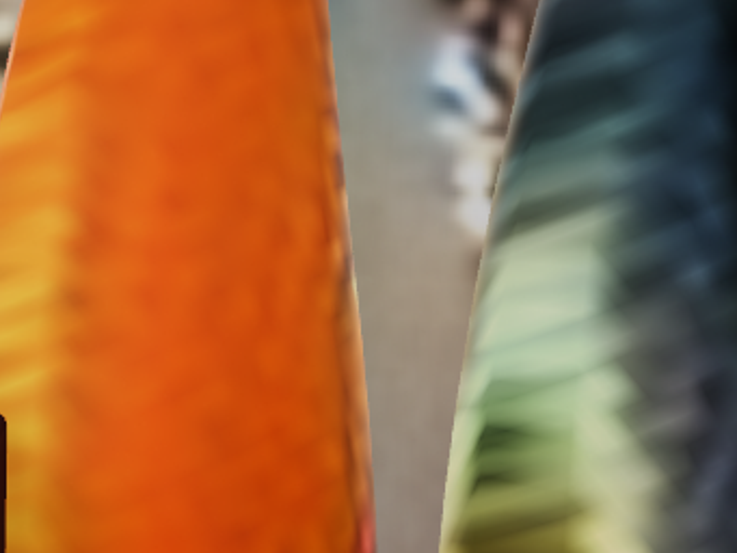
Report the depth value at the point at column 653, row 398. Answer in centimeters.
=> The camera is separated from the point at column 653, row 398 by 7.7 centimeters.
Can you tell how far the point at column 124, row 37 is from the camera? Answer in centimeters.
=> The distance from the camera to the point at column 124, row 37 is 7.9 centimeters.
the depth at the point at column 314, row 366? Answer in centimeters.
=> The camera sees the point at column 314, row 366 at a depth of 8.1 centimeters.
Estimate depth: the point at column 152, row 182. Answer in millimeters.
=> Looking through the camera, the point at column 152, row 182 is about 78 millimeters away.
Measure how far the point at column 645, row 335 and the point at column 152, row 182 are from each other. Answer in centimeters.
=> The point at column 152, row 182 lies at a distance from the point at column 645, row 335 of about 3.0 centimeters.
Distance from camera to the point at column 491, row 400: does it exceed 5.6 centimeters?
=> yes
